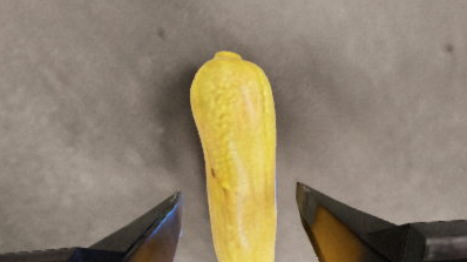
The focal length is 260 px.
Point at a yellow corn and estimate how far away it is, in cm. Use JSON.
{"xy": [217, 102], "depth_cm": 10.9}
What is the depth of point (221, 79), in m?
0.108
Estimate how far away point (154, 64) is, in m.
0.144
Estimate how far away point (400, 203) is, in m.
0.164
